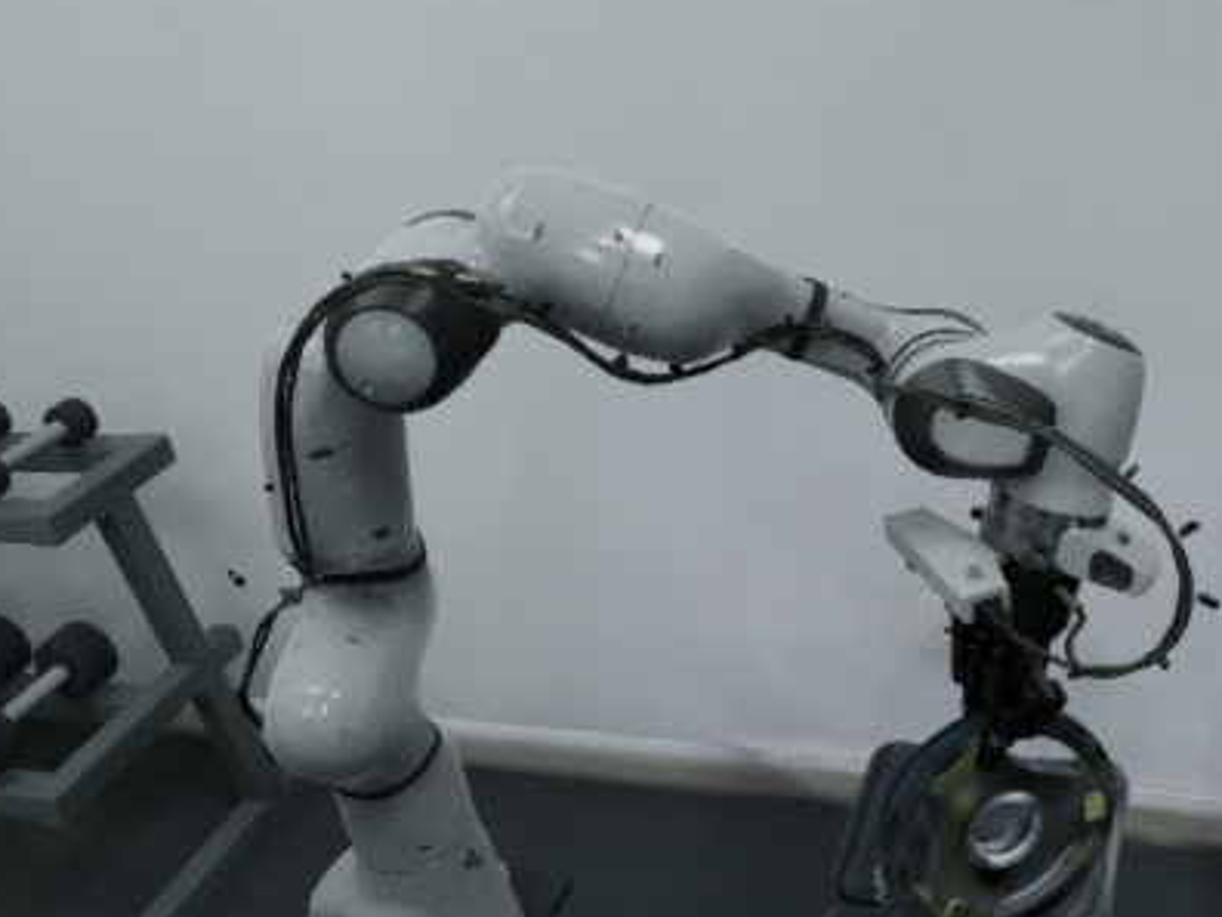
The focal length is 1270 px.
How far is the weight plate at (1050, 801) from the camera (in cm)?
101.7
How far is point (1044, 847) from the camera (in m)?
1.044
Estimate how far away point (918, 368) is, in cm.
89.8
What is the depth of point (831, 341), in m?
0.997
